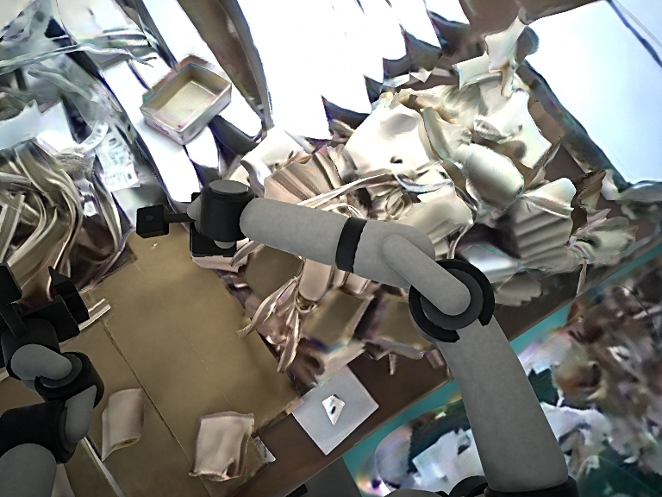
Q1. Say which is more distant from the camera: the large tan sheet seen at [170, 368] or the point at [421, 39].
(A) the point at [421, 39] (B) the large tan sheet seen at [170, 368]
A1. A

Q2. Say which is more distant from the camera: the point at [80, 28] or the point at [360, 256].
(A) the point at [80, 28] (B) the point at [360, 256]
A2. A

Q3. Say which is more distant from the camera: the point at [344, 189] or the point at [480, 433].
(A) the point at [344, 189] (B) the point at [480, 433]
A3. A

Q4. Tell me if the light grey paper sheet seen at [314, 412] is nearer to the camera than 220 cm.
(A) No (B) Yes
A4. B

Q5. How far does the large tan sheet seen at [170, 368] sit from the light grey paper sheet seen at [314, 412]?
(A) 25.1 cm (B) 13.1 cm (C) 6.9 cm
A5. A

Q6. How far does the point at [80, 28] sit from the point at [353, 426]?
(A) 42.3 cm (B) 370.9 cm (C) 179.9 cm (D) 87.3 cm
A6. D

